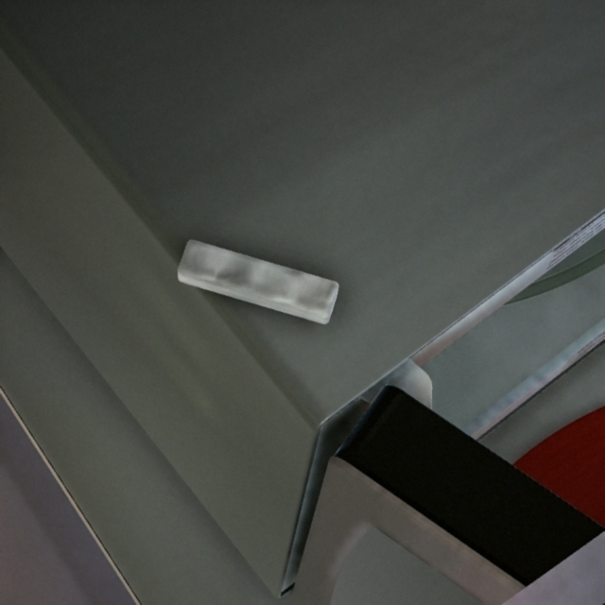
| sensor-to-small block at <284, 292> distance | 44.4 cm |
| estimated 3D distance, the spot at <301, 440> to the small block at <284, 292> | 5.0 cm |
| the spot at <200, 475> camera depth | 66.3 cm |
| the spot at <115, 258> depth | 53.3 cm |
| the spot at <579, 237> camera distance | 48.9 cm |
